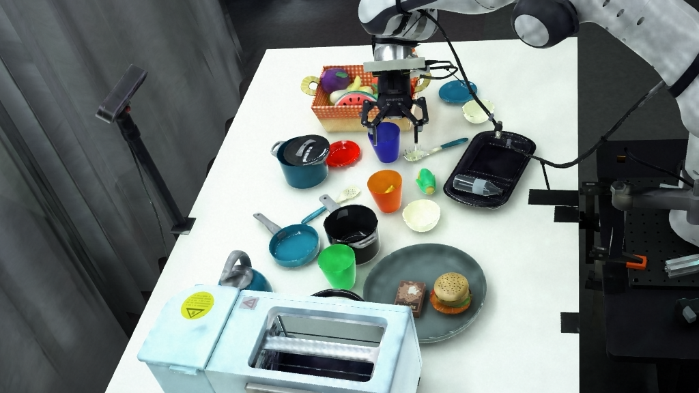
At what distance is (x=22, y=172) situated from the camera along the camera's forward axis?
2047 millimetres

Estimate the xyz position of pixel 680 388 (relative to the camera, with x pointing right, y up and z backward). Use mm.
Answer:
(794, -460, -1888)

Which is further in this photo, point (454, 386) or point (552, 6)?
point (454, 386)

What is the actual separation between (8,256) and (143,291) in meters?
0.874

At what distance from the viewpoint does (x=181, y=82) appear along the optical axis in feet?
9.799

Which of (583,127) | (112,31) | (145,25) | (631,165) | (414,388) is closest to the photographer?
(414,388)

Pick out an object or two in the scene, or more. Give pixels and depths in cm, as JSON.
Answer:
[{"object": "green cup", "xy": [336, 256], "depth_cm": 166.8}, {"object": "pot", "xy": [358, 235], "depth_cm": 176.8}, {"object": "cream bowl", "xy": [419, 211], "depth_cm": 177.4}, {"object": "teal frying pan", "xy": [300, 249], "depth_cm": 176.7}, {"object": "toy corn", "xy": [423, 181], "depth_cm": 180.3}, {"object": "orange cup", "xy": [381, 179], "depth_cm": 180.6}]

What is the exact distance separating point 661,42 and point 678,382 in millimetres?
948

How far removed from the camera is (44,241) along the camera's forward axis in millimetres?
2131

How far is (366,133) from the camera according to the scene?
2.027 meters

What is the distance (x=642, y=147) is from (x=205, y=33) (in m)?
1.918

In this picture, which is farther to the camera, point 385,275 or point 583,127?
point 583,127

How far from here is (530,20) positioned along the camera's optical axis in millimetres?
1358

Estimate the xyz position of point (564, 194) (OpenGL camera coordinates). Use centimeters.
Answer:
(47.7, 0.5, -175.0)

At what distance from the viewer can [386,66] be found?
5.565 ft

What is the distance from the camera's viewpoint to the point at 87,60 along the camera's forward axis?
2.340 metres

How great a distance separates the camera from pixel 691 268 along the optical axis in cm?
148.7

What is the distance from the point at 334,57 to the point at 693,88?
4.022 feet
